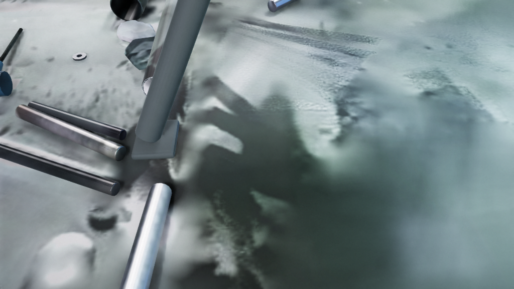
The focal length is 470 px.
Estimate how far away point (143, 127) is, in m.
0.347
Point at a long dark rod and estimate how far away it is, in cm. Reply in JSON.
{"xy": [12, 154], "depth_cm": 34.4}
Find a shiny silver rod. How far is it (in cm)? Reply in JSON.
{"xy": [137, 261], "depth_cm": 25.4}
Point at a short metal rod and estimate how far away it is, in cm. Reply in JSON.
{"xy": [87, 138], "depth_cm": 35.3}
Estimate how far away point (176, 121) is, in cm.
37.5
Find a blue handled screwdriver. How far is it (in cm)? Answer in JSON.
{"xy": [5, 82], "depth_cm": 41.1}
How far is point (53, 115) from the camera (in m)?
0.384
